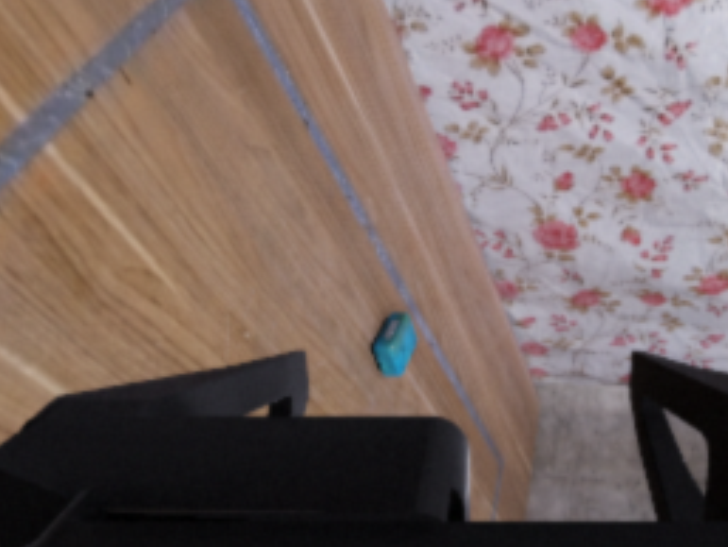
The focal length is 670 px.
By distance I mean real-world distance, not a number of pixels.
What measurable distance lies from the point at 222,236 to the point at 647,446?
1.602 ft

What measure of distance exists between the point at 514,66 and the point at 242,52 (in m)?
0.442

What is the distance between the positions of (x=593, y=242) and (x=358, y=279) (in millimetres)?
529

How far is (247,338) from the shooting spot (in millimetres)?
638

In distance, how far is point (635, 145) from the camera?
0.956 meters

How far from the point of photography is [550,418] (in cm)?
157.4

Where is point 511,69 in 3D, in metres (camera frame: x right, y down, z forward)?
(0.222, -0.298, 0.915)

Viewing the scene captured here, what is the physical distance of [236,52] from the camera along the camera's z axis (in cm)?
61.9

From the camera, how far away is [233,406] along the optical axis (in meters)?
0.151

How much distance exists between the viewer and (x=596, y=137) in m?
0.963

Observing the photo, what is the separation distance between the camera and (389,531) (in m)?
0.088

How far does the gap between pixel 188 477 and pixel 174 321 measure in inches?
18.36

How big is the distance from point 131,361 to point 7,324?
9.6 cm

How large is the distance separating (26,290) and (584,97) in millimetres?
749

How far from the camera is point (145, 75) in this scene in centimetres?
53.1

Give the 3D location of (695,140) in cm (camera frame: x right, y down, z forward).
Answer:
(51.2, -20.5, 92.3)

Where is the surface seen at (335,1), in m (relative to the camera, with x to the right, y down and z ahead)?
(-0.022, -0.320, 0.769)

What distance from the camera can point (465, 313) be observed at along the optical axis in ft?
3.743
